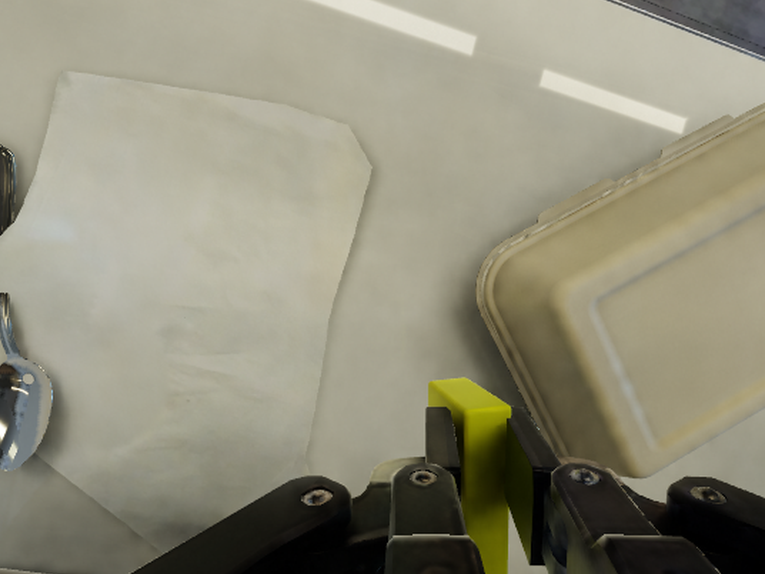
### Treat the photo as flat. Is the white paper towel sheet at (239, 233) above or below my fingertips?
above

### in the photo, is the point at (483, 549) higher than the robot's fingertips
no

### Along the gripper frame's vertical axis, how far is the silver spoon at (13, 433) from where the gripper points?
4 centimetres down

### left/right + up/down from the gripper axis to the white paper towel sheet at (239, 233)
12 centimetres left and 7 centimetres up

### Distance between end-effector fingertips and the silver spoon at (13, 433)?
26 centimetres

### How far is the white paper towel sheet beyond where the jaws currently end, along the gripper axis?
13 centimetres

